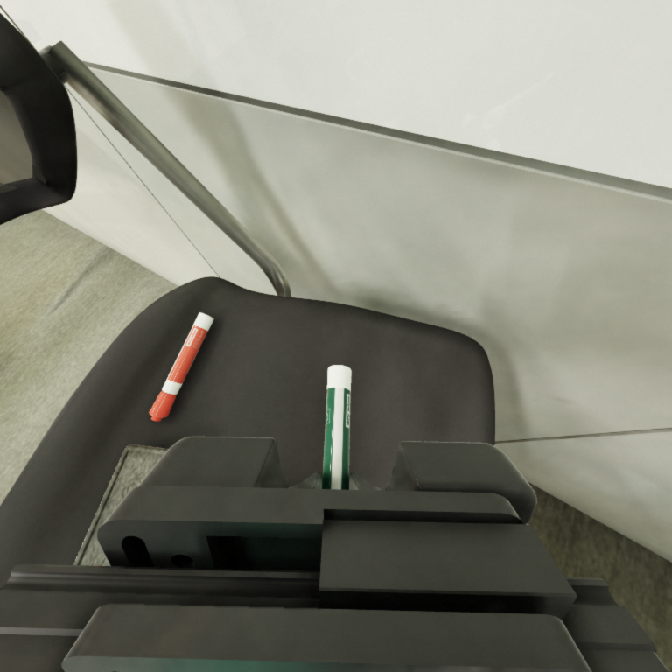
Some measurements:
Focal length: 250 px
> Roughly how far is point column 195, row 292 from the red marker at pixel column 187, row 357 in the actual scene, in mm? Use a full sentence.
Point column 195, row 292 and the red marker at pixel column 187, row 357 are 94 mm apart.
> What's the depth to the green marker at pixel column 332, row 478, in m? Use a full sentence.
Along the camera's viewing axis, the green marker at pixel column 332, row 478 is 0.138 m out.
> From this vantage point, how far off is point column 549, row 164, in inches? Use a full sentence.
Point column 549, row 164 appears at a camera distance of 6.3 in.
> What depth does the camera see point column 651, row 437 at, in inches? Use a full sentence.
From the lens, point column 651, row 437 is about 12.8 in away.
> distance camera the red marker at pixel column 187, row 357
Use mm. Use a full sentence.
The distance from the camera to the red marker at pixel column 187, row 357 is 272 mm.
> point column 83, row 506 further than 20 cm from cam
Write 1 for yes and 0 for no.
1
